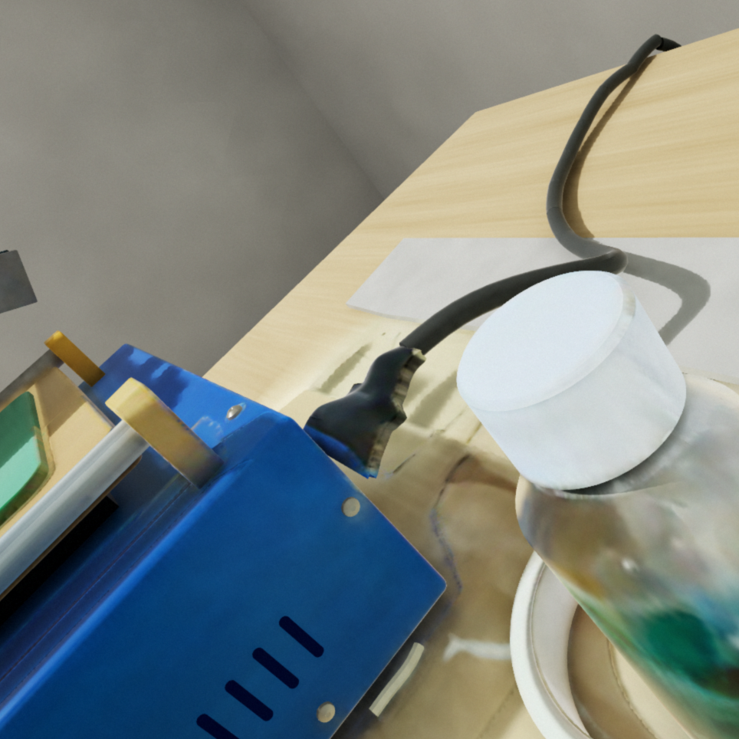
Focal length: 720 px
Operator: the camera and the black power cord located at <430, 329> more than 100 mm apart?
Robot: Yes
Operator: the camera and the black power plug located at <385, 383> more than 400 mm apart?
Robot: No
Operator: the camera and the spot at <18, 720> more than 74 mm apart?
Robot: Yes
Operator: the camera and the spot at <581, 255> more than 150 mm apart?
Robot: Yes
